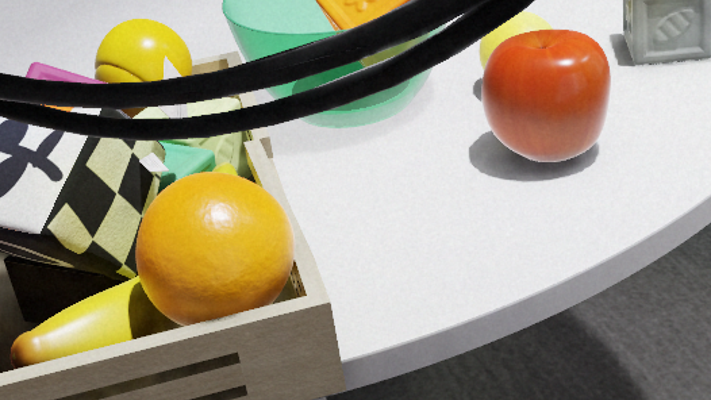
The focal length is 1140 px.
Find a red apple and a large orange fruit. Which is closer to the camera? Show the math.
Red apple: at (556, 76), depth: about 63.6 cm
Large orange fruit: at (219, 218), depth: about 49.1 cm
Comparison: 49.1 < 63.6
Closer to the camera: large orange fruit
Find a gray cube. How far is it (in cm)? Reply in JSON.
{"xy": [664, 22], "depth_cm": 76.3}
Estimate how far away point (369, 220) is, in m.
0.647
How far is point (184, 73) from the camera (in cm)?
70.0
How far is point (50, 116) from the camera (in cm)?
28.6
